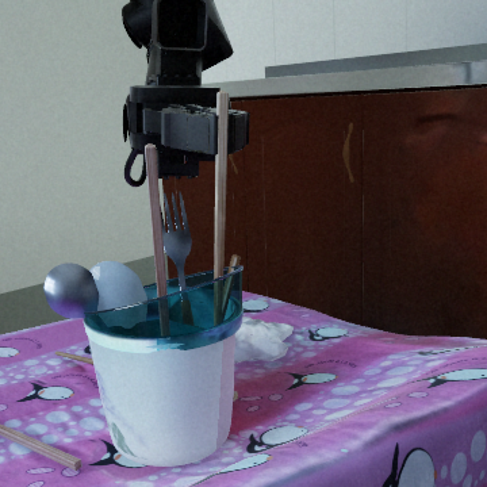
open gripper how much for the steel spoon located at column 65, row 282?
3.9 centimetres
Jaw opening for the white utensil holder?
10.6 centimetres
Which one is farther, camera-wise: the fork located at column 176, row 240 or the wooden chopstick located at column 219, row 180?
the fork
